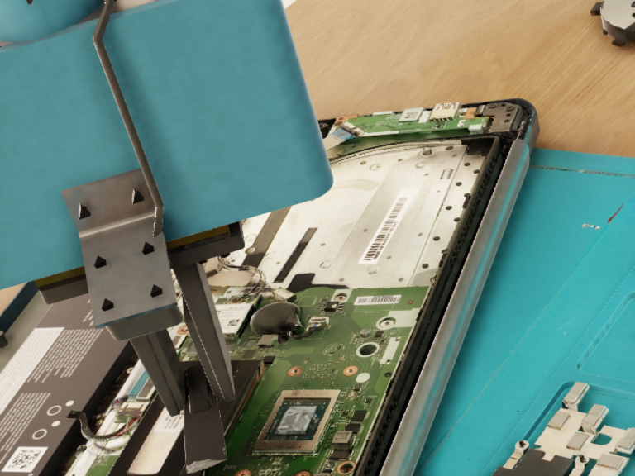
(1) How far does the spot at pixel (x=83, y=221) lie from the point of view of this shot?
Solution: It's roughly 0.458 metres from the lens.
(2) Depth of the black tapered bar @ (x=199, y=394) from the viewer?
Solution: Approximately 0.525 metres.
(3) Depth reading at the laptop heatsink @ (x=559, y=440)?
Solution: Around 0.521 metres.
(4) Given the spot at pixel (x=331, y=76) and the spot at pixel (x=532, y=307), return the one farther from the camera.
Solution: The spot at pixel (x=331, y=76) is further.
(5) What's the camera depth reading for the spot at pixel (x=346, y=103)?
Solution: It's 0.817 metres away.
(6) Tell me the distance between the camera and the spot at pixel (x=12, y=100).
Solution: 0.432 metres, roughly.
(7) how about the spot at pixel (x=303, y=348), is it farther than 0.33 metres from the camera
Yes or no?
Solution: yes
